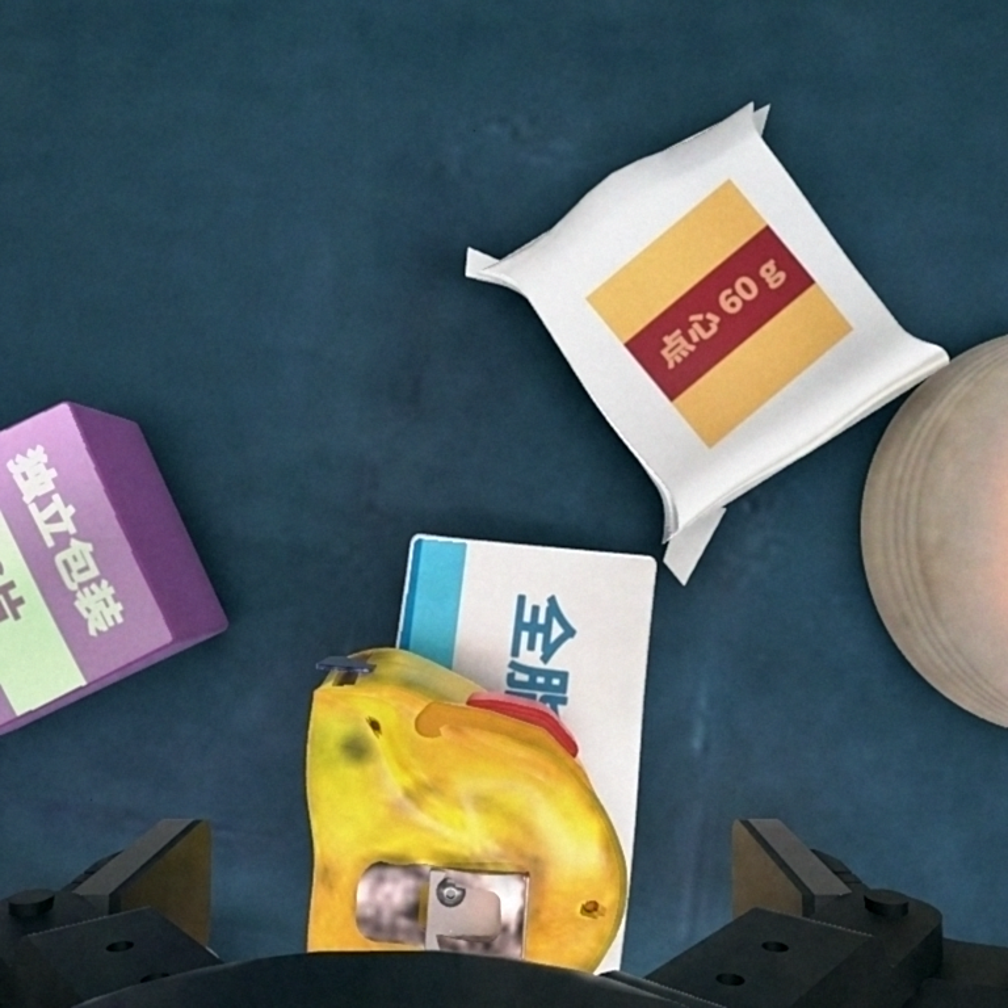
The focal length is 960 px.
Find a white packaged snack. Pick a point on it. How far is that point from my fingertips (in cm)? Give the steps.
Where the fingertips would meet: at (472, 868), depth: about 16.3 cm
White packaged snack: at (668, 278), depth: about 25.5 cm
Forward = object depth - fingertip depth = 25.5 - 16.3 = 9.2 cm
Right of the fingertips: about 4.9 cm
Down from the fingertips: about -12.2 cm
Distance = sqrt(forward^2 + right^2 + down^2) = sqrt(9.2^2 + 4.9^2 + (-12.2)^2) = 16.0 cm
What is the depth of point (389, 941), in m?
0.195
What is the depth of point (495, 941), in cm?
18.9
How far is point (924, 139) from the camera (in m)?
0.281
